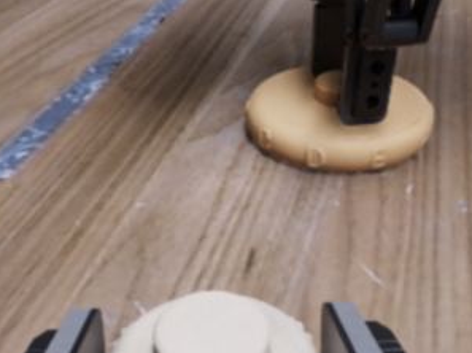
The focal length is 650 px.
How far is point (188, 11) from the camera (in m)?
0.48
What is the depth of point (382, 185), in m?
0.29
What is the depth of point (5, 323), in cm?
23.2
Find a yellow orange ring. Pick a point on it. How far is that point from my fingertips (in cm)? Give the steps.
Where the fingertips would meet: pixel (212, 348), depth ~ 15.4 cm
Yellow orange ring: pixel (312, 137), depth ~ 29.7 cm
Forward = object depth - fingertip depth = 29.7 - 15.4 = 14.3 cm
Right of the fingertips ~ 4.6 cm
Down from the fingertips ~ -7.5 cm
Distance = sqrt(forward**2 + right**2 + down**2) = sqrt(14.3**2 + 4.6**2 + (-7.5)**2) = 16.8 cm
